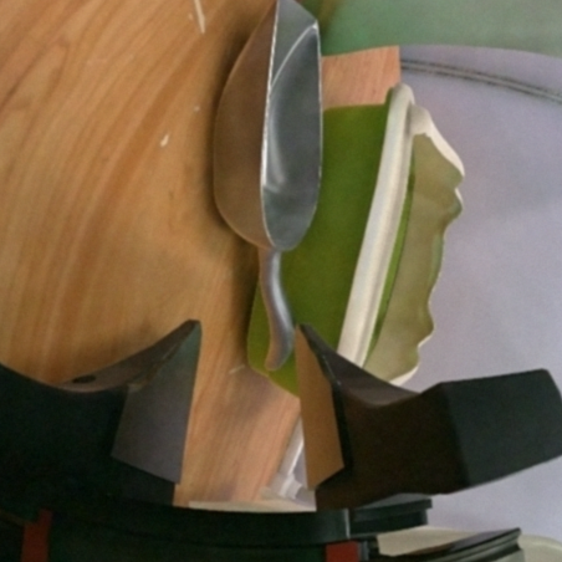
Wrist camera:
Between pixel (296, 124) and the grey scoop located at (250, 177), the lens is nearest to the grey scoop located at (250, 177).
Between pixel (335, 15) and pixel (4, 312), the lens is nearest to pixel (4, 312).
Between pixel (312, 450) and pixel (437, 20), the lens is nearest to pixel (312, 450).
Between pixel (526, 499) and pixel (8, 348), the lens is nearest to pixel (8, 348).
